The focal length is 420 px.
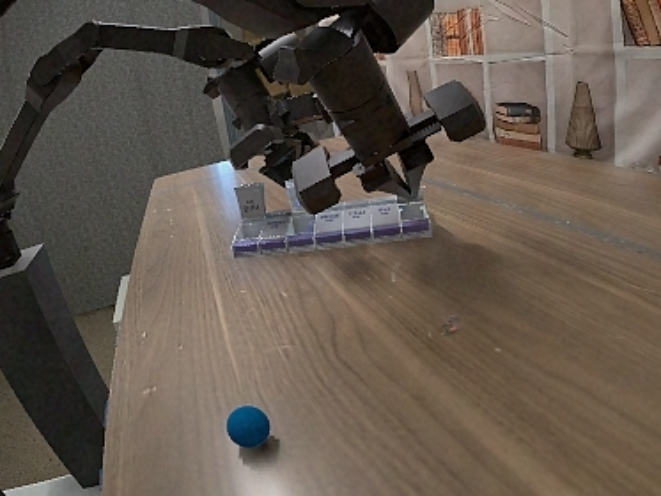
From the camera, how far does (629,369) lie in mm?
205

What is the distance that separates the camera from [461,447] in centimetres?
19.5

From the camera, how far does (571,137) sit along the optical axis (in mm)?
642

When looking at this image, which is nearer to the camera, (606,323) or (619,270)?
(606,323)

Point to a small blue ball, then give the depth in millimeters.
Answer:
(245, 426), 208 millimeters

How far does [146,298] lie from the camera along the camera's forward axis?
413 millimetres

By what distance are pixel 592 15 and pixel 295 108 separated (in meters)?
0.511

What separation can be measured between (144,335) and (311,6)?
0.987 ft

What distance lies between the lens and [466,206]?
515mm

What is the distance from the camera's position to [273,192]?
733 millimetres

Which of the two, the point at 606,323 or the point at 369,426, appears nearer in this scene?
the point at 369,426

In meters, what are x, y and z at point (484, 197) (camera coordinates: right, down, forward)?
(0.208, -0.066, 0.534)

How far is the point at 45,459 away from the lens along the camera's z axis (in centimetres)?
118.8

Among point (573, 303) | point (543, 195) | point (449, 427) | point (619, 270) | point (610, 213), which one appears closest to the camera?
point (449, 427)

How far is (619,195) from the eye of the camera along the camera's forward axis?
0.451 m

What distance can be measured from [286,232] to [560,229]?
30.5 centimetres

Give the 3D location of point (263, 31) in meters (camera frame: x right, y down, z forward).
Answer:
(-0.053, -0.160, 0.280)

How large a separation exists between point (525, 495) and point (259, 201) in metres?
0.423
